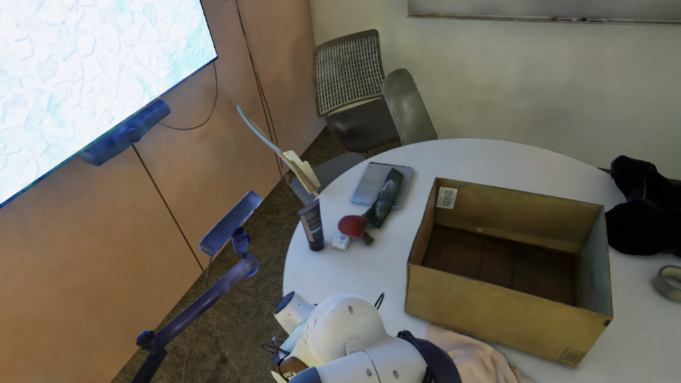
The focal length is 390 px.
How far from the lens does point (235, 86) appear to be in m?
2.144

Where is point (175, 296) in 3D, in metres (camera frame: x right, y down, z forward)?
(-0.896, 0.568, 2.097)

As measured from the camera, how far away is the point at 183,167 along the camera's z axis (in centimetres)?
194.1

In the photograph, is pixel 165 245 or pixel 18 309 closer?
pixel 18 309

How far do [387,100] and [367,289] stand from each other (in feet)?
3.021

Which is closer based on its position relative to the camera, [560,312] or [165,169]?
[560,312]

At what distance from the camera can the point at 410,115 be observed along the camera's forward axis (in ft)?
6.662

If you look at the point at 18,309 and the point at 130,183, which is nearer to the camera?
the point at 18,309

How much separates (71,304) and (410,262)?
1.408m

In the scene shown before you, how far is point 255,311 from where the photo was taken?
80.48 inches

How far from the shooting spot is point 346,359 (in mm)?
470

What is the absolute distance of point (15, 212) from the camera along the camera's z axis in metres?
1.305

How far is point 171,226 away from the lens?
195.4cm

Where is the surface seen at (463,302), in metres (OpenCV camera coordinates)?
(0.324, 0.292, 1.015)

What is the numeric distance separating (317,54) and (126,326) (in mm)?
1785

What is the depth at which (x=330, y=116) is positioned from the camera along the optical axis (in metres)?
2.536

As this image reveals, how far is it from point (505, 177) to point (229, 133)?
4.811 ft

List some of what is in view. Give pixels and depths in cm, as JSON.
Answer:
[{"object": "dark squeeze tube", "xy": [316, 231], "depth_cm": 131.8}, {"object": "cardboard box", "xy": [467, 258], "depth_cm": 128.6}]
